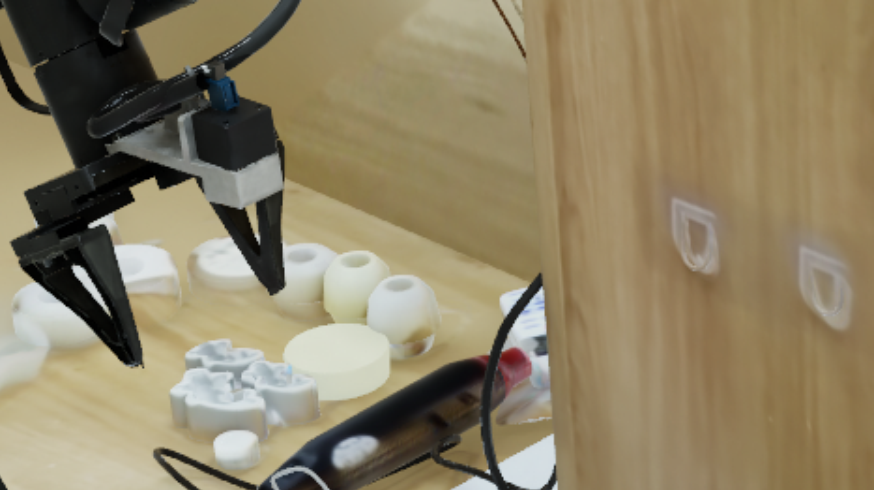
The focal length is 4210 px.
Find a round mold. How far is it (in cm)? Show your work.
Pixel: (403, 311)
Opposite edges: (391, 277), (414, 356)
Apparent size = sqrt((414 - 391)^2 + (356 - 277)^2) = 82 px
Physical size: about 5.4 cm
Distance from the camera = focal length * physical size / apparent size = 4210 * 5.4 / 82 = 277.2 cm
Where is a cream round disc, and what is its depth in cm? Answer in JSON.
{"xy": [347, 348], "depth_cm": 274.0}
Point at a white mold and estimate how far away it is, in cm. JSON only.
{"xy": [285, 401], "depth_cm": 269.1}
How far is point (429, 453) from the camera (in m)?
2.638
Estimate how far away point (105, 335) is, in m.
2.126
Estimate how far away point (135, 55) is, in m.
2.124
